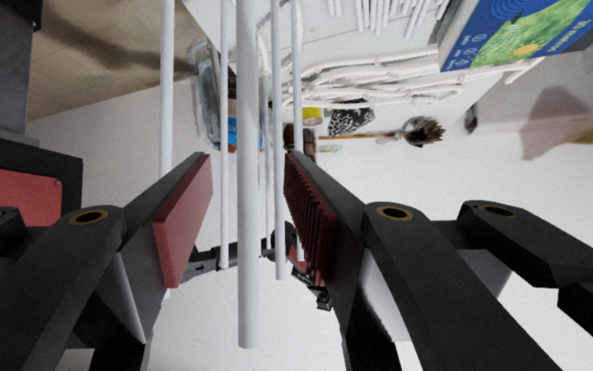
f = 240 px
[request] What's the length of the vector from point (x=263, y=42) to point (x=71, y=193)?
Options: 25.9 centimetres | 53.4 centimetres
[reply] 53.4 centimetres
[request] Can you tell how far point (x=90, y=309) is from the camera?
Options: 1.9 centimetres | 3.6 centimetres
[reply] 3.6 centimetres
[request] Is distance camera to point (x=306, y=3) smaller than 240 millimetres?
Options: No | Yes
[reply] No
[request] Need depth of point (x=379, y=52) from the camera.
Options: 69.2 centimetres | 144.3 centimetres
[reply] 69.2 centimetres
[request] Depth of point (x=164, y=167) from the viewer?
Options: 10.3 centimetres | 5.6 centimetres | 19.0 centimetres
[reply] 19.0 centimetres
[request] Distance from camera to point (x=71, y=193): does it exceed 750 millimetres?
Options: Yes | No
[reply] No
